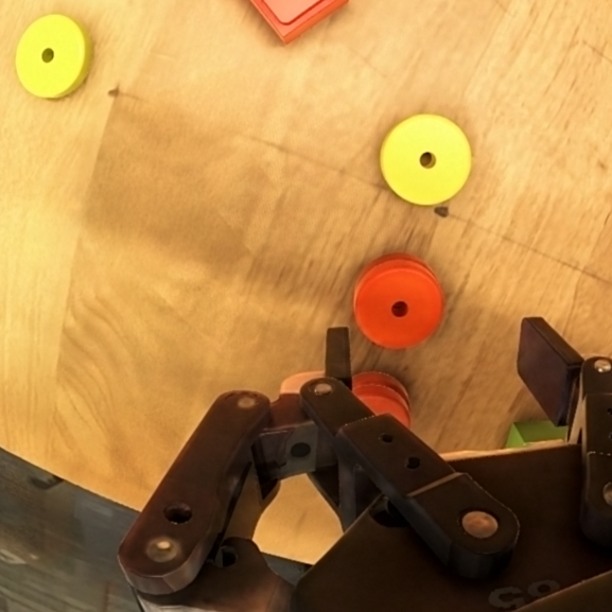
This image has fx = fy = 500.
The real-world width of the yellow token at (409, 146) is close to 3.7 cm.
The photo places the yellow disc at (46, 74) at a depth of 18.2 cm.
